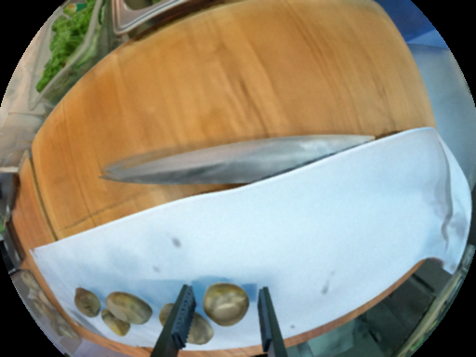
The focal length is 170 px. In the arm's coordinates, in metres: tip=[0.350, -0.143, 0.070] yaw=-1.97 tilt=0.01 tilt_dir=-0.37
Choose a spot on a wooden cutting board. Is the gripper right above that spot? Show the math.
Wooden cutting board: pixel (54, 238)
Where the gripper would land: (225, 292)
Error right in the picture ≈ -0.222 m
Error up in the picture ≈ 0.017 m
Picture right, in the arm's axes = (cos(yaw), sin(yaw)) = (cos(-1.97), sin(-1.97)) = (-0.389, -0.921)
Picture up, in the arm's axes = (-sin(yaw), cos(yaw)) = (0.921, -0.389)
Move = error right × picture right + error up × picture up = -0.222 × (-0.389, -0.921) + 0.017 × (0.921, -0.389) = (0.102, 0.198) m
Target = tip + move = (0.350, -0.143) + (0.102, 0.198) = (0.452, 0.055) m
Length of the move = √(0.102² + 0.198²) = 0.223 m
Lined up (within 0.02 m)? 0.223 ≥ 0.02, so no
